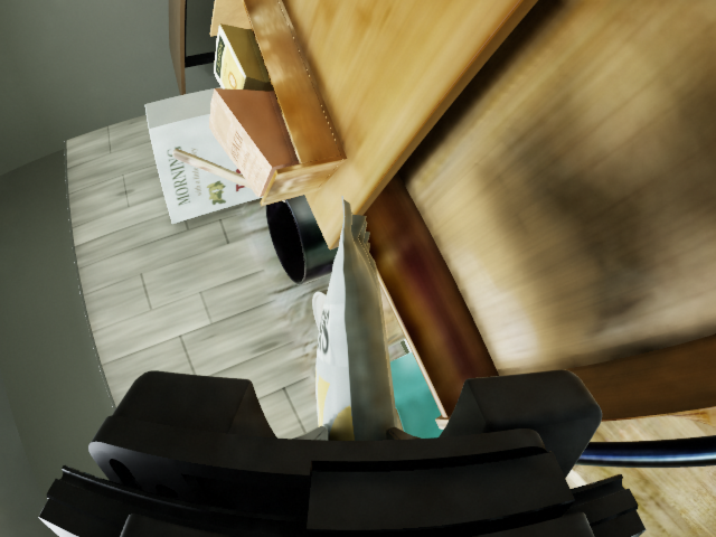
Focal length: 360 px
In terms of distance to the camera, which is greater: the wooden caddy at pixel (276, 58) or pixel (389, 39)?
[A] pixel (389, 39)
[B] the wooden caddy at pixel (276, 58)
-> [B] the wooden caddy at pixel (276, 58)
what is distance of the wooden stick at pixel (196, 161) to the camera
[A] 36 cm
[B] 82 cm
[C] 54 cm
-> [A] 36 cm
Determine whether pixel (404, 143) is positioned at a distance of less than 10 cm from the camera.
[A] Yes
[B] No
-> [B] No
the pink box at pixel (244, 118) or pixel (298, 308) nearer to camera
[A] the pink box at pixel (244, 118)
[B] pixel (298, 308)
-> [A] the pink box at pixel (244, 118)
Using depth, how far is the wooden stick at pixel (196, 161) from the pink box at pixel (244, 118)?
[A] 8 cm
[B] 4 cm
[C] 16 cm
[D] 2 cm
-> [C] 16 cm
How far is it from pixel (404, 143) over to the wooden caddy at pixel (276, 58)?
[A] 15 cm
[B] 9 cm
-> [A] 15 cm
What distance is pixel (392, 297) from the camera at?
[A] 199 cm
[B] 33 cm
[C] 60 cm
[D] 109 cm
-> [B] 33 cm
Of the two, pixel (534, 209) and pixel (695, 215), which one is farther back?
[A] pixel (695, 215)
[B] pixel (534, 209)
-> [B] pixel (534, 209)
